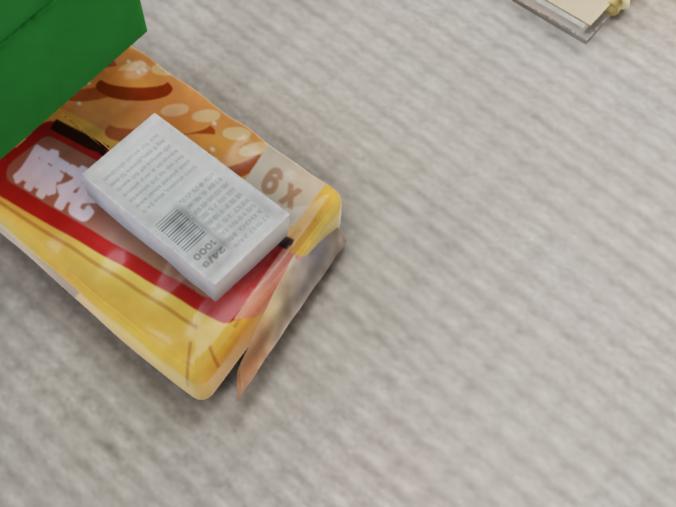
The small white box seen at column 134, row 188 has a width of 0.032 metres.
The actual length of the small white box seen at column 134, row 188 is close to 0.055 metres.
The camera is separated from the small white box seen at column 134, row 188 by 0.303 metres.
